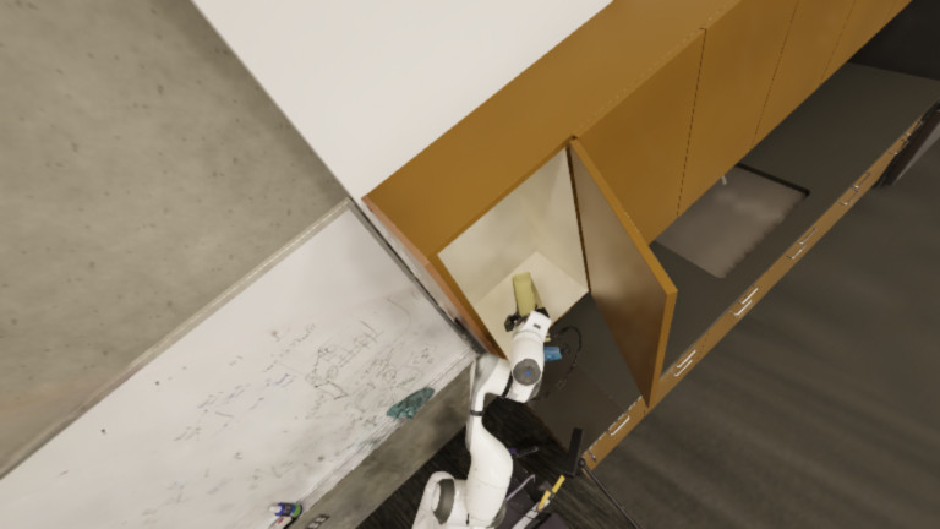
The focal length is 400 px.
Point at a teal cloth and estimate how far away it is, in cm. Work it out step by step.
Position in the image: (402, 409)
Edges: (394, 417), (434, 392)
Apparent span = √((434 − 394)² + (417 − 392)²) = 47 px
Physical span ≈ 23.4 cm
Distance = focal length × physical span / apparent span = 400 × 23.4 / 47 = 199.1 cm
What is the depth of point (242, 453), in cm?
157.0
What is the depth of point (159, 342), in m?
1.129
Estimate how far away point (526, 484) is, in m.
1.654
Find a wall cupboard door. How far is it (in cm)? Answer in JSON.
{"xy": [617, 273], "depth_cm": 97.7}
